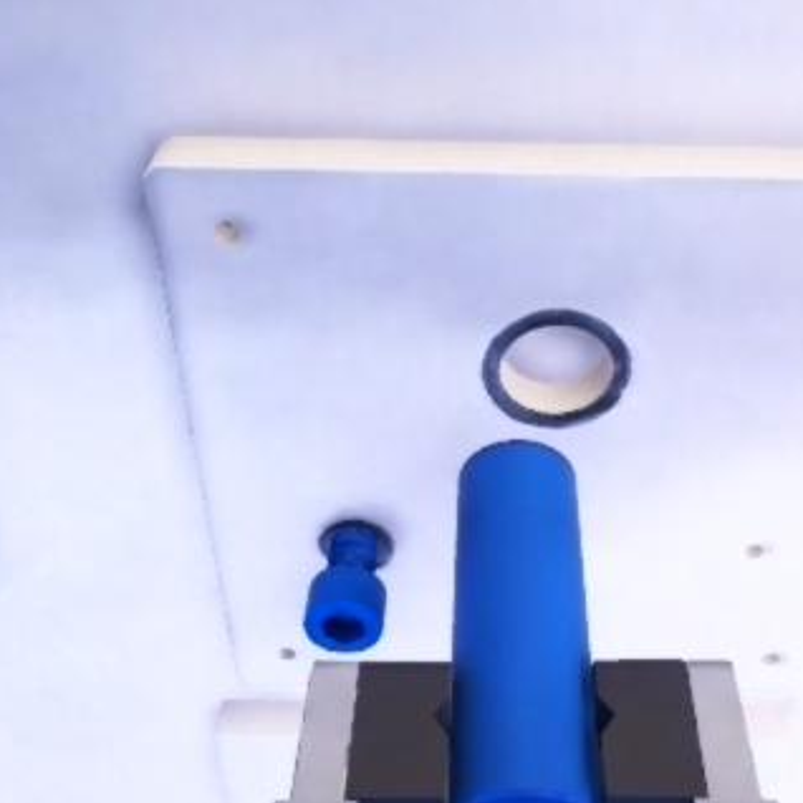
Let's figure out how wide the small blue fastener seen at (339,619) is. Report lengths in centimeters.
My estimate is 1.2 centimeters.

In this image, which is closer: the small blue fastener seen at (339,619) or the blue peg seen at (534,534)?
The blue peg, I think.

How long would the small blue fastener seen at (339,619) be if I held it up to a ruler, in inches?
It's 0.8 inches long.

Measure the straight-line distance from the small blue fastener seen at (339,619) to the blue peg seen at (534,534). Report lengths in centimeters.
They're about 6.2 centimeters apart.

